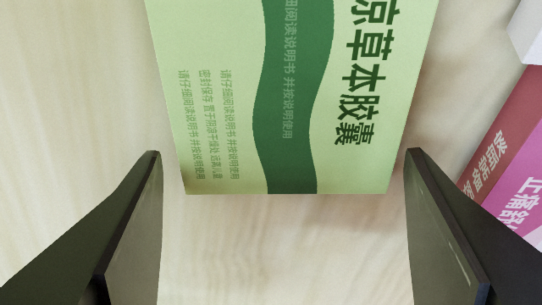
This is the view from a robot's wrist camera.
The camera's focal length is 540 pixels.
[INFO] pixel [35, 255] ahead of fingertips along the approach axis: 4.5 cm
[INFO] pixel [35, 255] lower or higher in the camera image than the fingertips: lower
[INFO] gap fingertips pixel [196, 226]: 7.2 cm
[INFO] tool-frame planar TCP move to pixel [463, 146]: 6.7 cm to the right, 0.4 cm up
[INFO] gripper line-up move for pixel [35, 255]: 12.0 cm to the left, 7.2 cm down
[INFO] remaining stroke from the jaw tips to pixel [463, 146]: 1.8 cm
